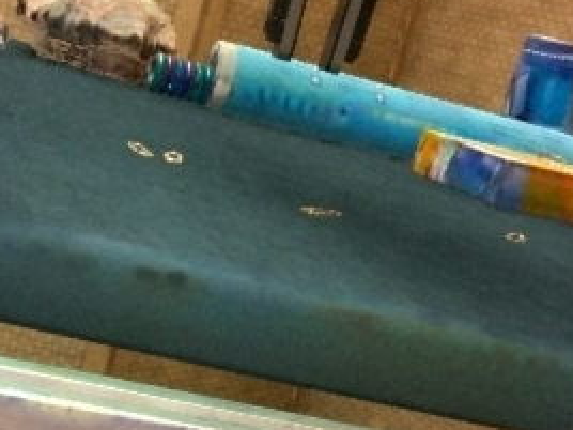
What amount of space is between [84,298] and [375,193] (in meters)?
0.329

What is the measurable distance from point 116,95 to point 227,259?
446 mm

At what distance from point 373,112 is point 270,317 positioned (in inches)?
22.13

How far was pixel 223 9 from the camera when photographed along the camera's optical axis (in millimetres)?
1569

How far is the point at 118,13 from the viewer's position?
0.902 metres

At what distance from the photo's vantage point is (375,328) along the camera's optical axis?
1.233ft

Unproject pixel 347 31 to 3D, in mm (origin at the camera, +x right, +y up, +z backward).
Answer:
(27, 81, -585)

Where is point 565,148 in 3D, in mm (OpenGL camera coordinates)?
(203, 47, -967)

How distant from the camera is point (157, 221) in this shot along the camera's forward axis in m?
0.407

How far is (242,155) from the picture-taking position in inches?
26.35

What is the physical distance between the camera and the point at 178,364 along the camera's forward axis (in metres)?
1.735

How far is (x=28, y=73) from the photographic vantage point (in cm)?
78.2

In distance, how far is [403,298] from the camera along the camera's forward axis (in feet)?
1.301

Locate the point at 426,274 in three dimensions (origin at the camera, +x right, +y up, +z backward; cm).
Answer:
(4.9, -2.1, -45.4)

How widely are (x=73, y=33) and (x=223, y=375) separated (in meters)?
0.998

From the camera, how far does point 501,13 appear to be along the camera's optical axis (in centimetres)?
176.3
